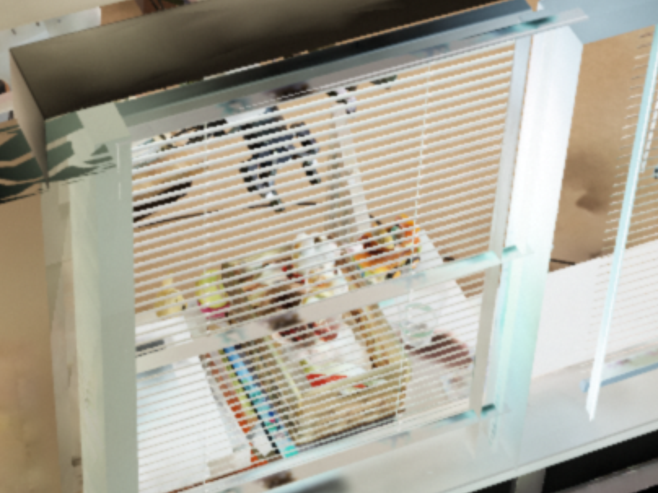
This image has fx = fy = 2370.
the spot at <499, 7> camera depth	10.0 ft
the spot at <10, 349> camera distance	10.3 ft
the spot at <367, 383> observed depth	11.8 ft
lens-to-spot at <266, 449> distance	12.0 ft
the spot at <10, 349>–the spot at <637, 192> distance	9.2 ft
